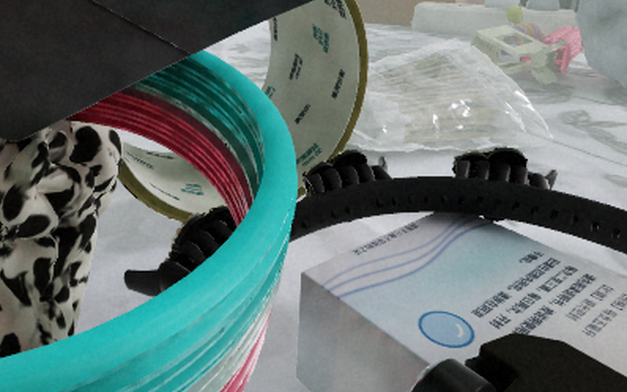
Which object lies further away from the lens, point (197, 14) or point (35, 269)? Point (35, 269)
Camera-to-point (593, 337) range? About 0.084 metres
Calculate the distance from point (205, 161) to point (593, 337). About 0.065 metres
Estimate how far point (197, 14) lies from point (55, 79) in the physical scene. About 0.023 metres
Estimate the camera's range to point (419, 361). About 0.077 metres
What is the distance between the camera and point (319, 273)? About 0.094 metres
